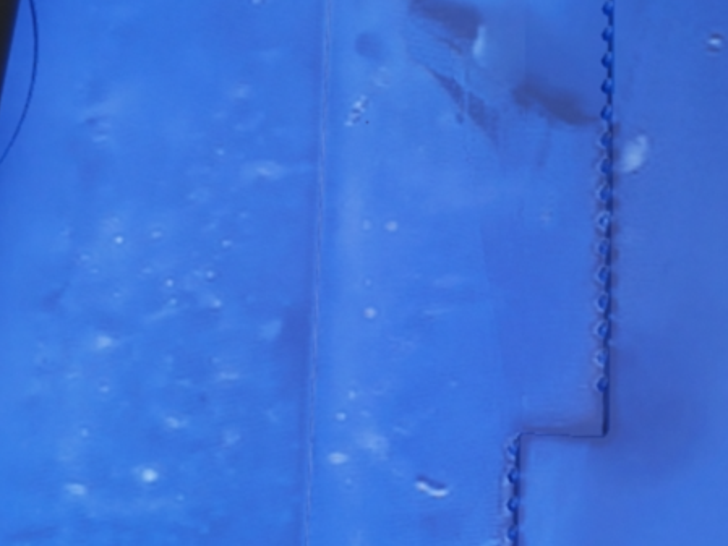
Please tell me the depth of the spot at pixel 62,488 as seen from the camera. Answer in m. 0.486
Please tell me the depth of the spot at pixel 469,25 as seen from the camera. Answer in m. 0.511
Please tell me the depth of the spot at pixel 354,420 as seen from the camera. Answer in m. 0.492
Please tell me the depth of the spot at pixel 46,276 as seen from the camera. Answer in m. 0.496
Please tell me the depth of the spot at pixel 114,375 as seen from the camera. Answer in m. 0.491
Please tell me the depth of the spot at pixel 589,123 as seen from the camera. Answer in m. 0.507
